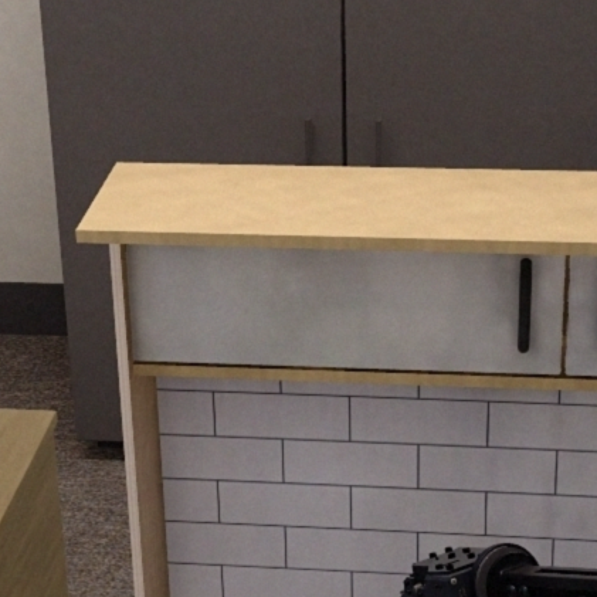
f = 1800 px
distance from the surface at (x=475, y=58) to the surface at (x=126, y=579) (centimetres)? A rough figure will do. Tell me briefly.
approx 88 cm

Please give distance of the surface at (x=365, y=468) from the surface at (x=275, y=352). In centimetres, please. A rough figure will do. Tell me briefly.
roughly 15 cm

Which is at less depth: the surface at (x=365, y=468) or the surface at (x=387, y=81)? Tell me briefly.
Should be the surface at (x=365, y=468).

